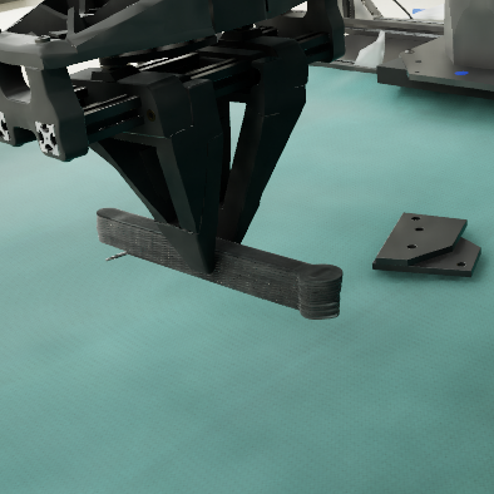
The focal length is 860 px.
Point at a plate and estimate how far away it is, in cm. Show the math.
Position in the image: (436, 233)
Endpoints: (387, 237), (456, 245)
Size in the image = √((456 − 387)² + (245 − 237)²) = 69 px
Real size ≈ 3.8 cm
Distance from the camera = focal length × real size / size in the image = 860 × 3.8 / 69 = 47.4 cm
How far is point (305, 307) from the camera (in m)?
0.330
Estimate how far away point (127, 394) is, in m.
0.378
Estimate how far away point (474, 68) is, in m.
0.697
